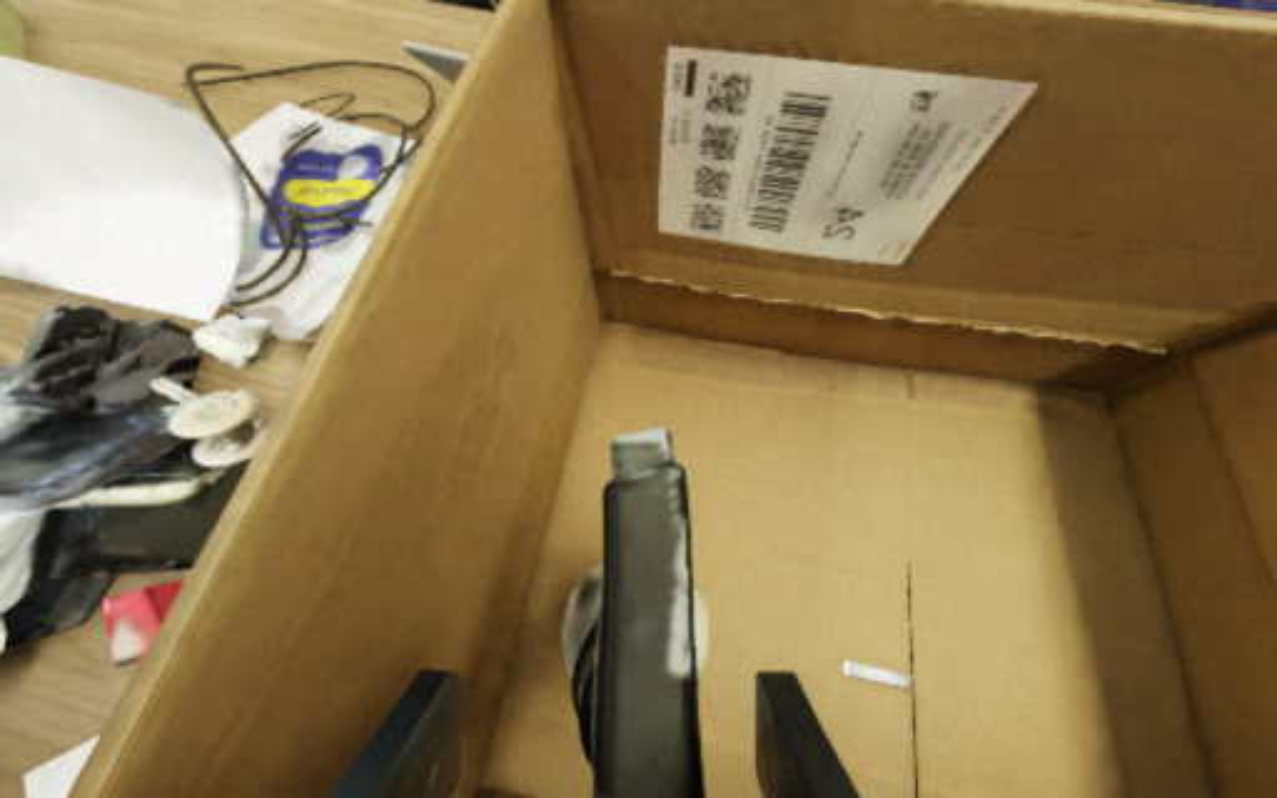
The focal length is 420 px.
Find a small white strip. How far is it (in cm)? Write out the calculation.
Position in the image: (896, 677)
Edges: (843, 667), (909, 682)
Size in the image = sqrt((909 - 843)**2 + (682 - 667)**2) = 68 px
Actual size ~ 4.5 cm
Distance from the camera = focal length * actual size / size in the image = 420 * 4.5 / 68 = 27.8 cm
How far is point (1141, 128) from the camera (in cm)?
17.9
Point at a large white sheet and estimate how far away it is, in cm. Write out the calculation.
Position in the image: (93, 145)
Edges: (89, 295), (136, 90)
Size in the image = sqrt((136 - 89)**2 + (295 - 90)**2) = 210 px
Actual size ~ 18.5 cm
Distance from the camera = focal length * actual size / size in the image = 420 * 18.5 / 210 = 37.0 cm
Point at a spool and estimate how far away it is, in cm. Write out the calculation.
Position in the image: (238, 437)
Edges: (205, 396), (238, 461)
Size in the image = sqrt((238 - 205)**2 + (461 - 396)**2) = 73 px
Actual size ~ 5.7 cm
Distance from the camera = focal length * actual size / size in the image = 420 * 5.7 / 73 = 32.8 cm
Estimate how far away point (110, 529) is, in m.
0.326
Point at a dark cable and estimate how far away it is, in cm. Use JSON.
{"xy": [190, 76], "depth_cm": 34.2}
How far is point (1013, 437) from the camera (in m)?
0.354
